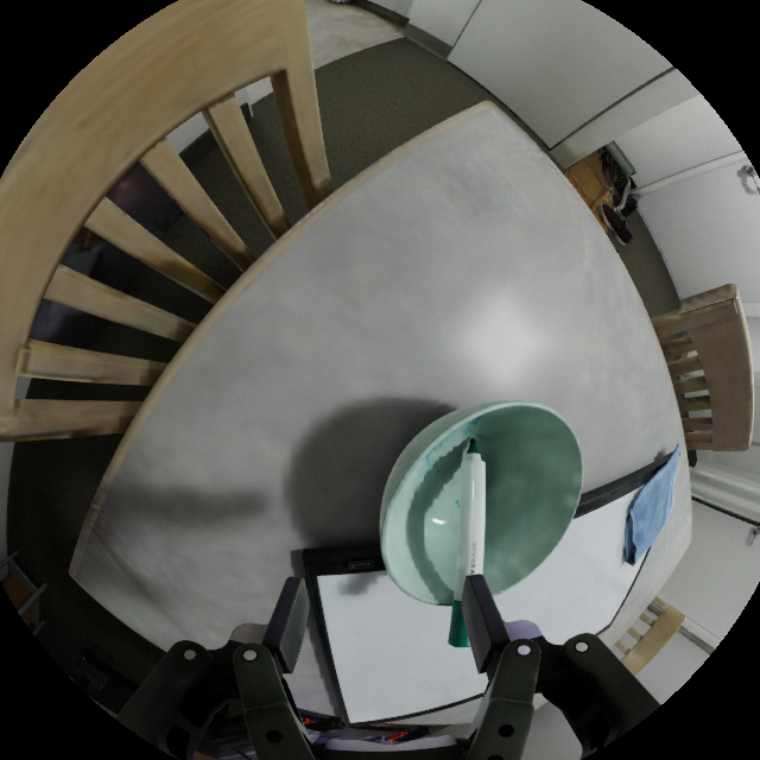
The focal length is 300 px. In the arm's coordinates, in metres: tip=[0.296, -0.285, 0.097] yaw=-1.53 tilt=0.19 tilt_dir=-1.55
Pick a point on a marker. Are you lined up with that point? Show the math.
Marker: at (473, 499)
Going straight down, the gripper lands at: (355, 483)
Error right in the image ≈ 0.075 m
Error up in the image ≈ 0.000 m
Image right, in the arm's axes = (cos(yaw), sin(yaw)) = (cos(-1.53), sin(-1.53)) = (0.041, -0.999)
Image up, in the arm's axes = (-sin(yaw), cos(yaw)) = (0.999, 0.041)
Move = error right × image right + error up × image up = 0.075 × (0.041, -0.999) + 0.000 × (0.999, 0.041) = (0.003, -0.075) m
New position = tip + move = (0.296, -0.285) + (0.003, -0.075) = (0.299, -0.360) m
Length of the move = √(0.003² + (-0.075)²) = 0.075 m
Lined up (within 0.02 m)? 0.075 ≥ 0.02, so no
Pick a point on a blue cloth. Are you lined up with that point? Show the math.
Blue cloth: at (656, 492)
Going straight down, the gripper lands at: (355, 483)
Error right in the image ≈ 0.417 m
Error up in the image ≈ -0.087 m
Image right, in the arm's axes = (cos(yaw), sin(yaw)) = (cos(-1.53), sin(-1.53)) = (0.041, -0.999)
Image up, in the arm's axes = (-sin(yaw), cos(yaw)) = (0.999, 0.041)
Move = error right × image right + error up × image up = 0.417 × (0.041, -0.999) + (-0.087) × (0.999, 0.041) = (-0.070, -0.420) m
New position = tip + move = (0.296, -0.285) + (-0.070, -0.420) = (0.226, -0.705) m
Length of the move = √((-0.070)² + (-0.420)²) = 0.426 m
Lined up (within 0.02 m)? 0.426 ≥ 0.02, so no
